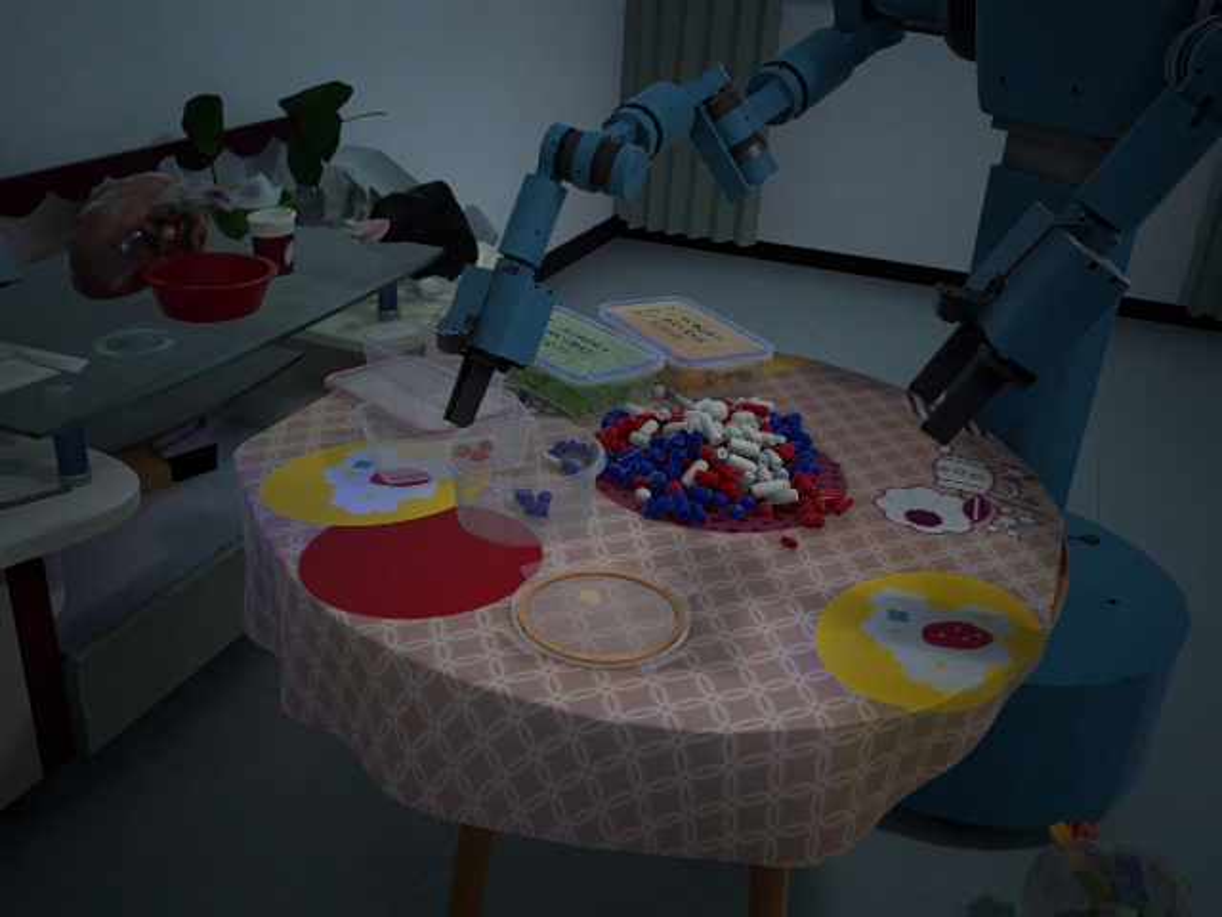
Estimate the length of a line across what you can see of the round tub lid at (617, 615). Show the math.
Real span ≈ 15.3 cm
Edges: (512, 603), (688, 624)
Span in pixels = √((688 − 512)² + (624 − 603)²) = 177 px
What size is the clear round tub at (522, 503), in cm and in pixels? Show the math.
Real span ≈ 13.3 cm
Edges: (454, 481), (595, 481)
Span in pixels = 595 − 454 = 141 px
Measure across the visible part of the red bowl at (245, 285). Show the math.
Real span ≈ 14.7 cm
Edges: (151, 287), (266, 287)
Span in pixels = 266 − 151 = 115 px
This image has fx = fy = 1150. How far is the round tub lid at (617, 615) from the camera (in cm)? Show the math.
Distance from the camera = focal length × real span / span in pixels = 1150 × 15.3 / 177 = 99.4 cm
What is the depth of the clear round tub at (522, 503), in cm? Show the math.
Distance from the camera = focal length × real span / span in pixels = 1150 × 13.3 / 141 = 108.5 cm
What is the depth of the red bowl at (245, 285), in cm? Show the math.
Distance from the camera = focal length × real span / span in pixels = 1150 × 14.7 / 115 = 147.0 cm
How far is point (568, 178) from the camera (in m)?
1.200
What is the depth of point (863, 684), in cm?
92.0
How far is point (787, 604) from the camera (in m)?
1.022
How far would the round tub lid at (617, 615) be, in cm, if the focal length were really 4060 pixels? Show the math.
Distance from the camera = focal length × real span / span in pixels = 4060 × 15.3 / 177 = 350.9 cm
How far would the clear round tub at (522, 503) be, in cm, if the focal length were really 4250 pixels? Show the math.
Distance from the camera = focal length × real span / span in pixels = 4250 × 13.3 / 141 = 400.9 cm
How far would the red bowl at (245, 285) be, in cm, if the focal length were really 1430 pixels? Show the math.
Distance from the camera = focal length × real span / span in pixels = 1430 × 14.7 / 115 = 182.8 cm
